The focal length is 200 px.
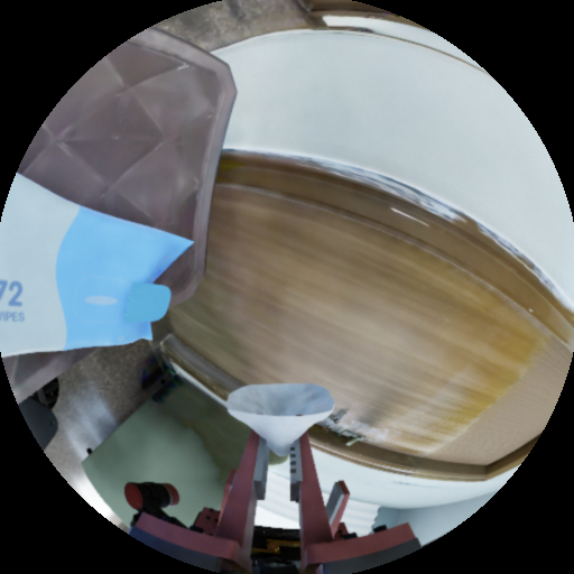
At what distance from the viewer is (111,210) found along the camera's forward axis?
113 millimetres

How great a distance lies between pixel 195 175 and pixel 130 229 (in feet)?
0.367

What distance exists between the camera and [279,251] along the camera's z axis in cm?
43.6

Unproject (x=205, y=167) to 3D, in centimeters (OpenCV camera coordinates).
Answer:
(-9.0, -13.2, 18.4)

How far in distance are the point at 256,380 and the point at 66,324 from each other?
2.481 ft

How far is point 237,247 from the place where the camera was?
0.483 metres

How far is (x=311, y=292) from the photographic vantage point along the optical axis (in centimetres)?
44.5

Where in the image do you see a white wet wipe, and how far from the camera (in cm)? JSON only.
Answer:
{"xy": [286, 398], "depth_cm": 13.2}

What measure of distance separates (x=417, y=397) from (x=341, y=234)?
50.0cm

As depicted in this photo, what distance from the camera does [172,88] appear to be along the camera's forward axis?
0.094 meters

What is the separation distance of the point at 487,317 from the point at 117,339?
1.872 ft

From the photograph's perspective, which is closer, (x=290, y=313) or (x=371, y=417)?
(x=290, y=313)

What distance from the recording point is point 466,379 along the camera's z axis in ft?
1.119

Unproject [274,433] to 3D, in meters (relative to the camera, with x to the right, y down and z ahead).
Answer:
(-0.005, 0.060, 0.068)

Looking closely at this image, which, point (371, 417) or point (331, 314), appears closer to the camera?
point (331, 314)

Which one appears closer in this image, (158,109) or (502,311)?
(158,109)

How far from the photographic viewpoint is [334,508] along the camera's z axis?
0.078 meters

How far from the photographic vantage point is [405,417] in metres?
0.488
